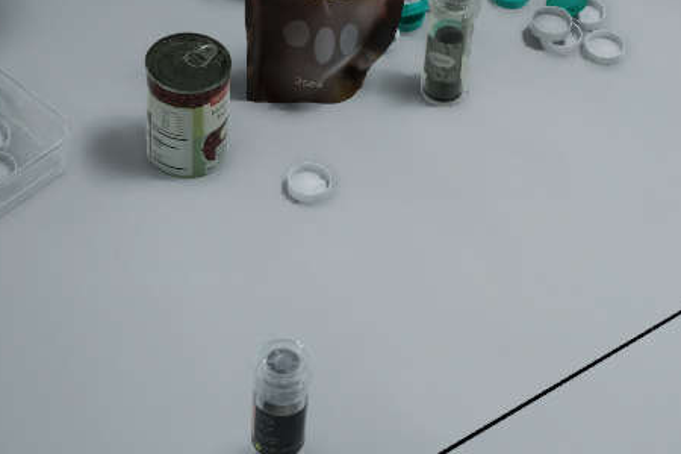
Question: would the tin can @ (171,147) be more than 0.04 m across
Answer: Yes.

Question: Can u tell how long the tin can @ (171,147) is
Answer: 0.13 m.

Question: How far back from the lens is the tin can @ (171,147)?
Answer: 1.94 m.

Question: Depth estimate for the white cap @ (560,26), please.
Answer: 2.14 m.

